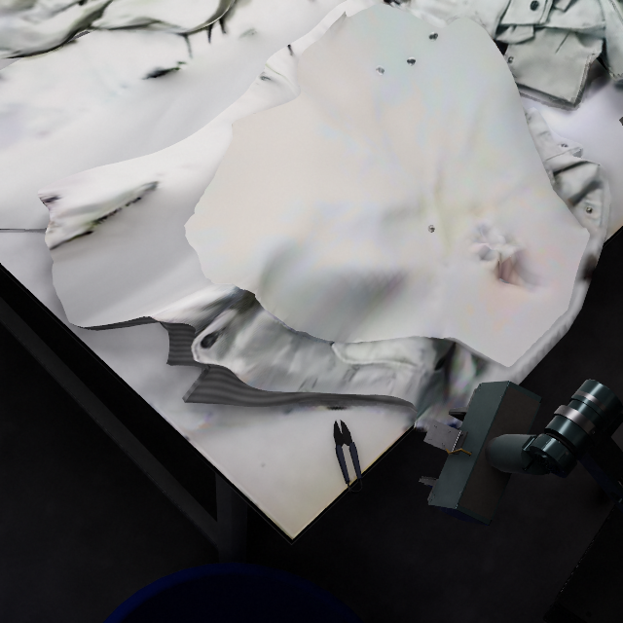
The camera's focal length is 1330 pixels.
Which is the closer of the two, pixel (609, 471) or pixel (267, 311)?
pixel (609, 471)
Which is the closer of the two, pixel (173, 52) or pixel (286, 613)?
pixel (173, 52)
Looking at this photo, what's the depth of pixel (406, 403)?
1.85 m
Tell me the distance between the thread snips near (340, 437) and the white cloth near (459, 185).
0.41 m
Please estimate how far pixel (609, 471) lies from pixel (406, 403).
0.56 m
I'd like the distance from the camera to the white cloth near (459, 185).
1.93 m
